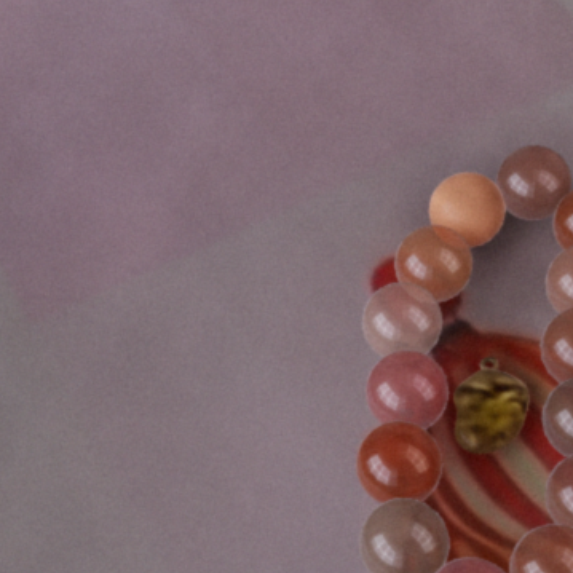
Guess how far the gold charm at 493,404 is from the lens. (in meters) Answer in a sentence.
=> The range from the camera to the gold charm at 493,404 is 0.156 metres.
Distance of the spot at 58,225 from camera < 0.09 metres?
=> no
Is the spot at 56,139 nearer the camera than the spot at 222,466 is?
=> no
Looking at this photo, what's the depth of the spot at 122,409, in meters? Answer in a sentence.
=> The photo places the spot at 122,409 at a depth of 0.163 metres.
